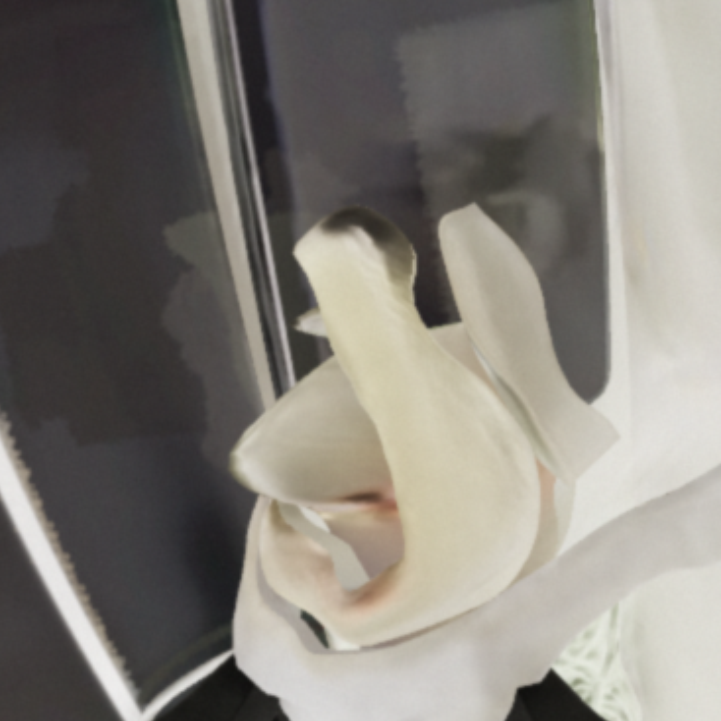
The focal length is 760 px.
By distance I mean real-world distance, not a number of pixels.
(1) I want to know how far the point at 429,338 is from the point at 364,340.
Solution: 7mm
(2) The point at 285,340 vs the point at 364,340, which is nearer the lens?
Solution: the point at 364,340
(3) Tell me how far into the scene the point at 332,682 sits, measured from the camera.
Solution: 74mm
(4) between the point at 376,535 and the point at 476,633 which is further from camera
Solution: the point at 376,535
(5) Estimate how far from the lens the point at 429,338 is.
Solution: 81mm
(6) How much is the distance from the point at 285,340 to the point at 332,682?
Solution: 79mm
